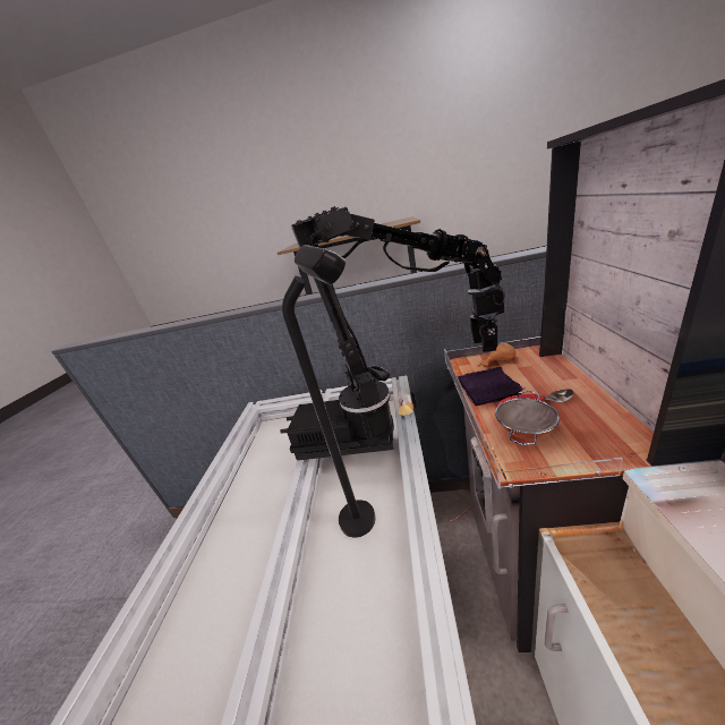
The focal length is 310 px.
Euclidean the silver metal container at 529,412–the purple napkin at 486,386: 10.7 cm.
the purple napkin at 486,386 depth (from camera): 64.4 cm.
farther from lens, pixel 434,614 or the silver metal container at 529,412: The silver metal container at 529,412.
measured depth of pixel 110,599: 100.7 cm.
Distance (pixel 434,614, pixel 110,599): 122.3 cm.
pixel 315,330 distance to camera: 84.9 cm.
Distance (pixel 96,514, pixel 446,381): 161.4 cm.
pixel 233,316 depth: 84.1 cm.
